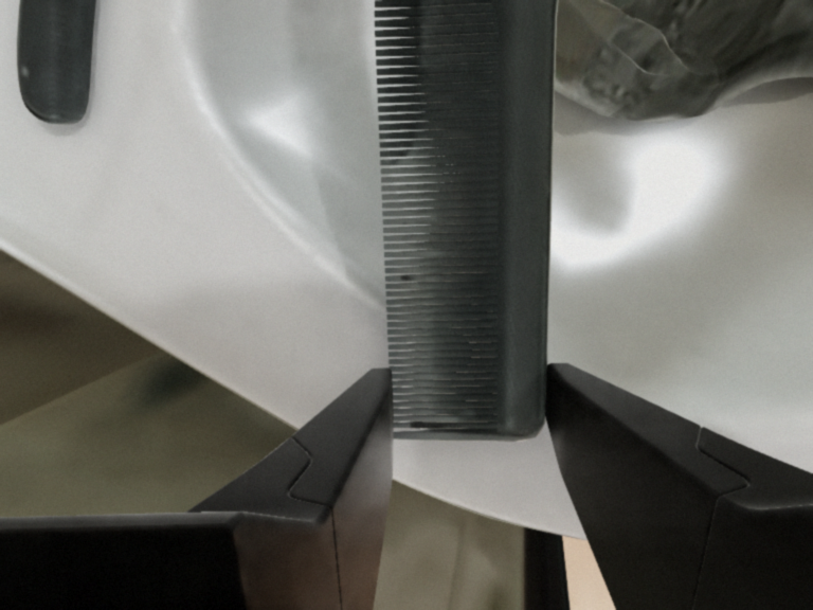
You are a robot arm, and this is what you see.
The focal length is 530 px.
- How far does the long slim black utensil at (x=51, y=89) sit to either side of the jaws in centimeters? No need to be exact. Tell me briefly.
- About 9 cm to the left, I think.
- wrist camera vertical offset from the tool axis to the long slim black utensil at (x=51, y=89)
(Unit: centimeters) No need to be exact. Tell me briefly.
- Target offset 6 cm up.
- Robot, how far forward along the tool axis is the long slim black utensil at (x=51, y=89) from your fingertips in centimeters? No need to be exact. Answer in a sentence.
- The long slim black utensil at (x=51, y=89) is 4 cm ahead.
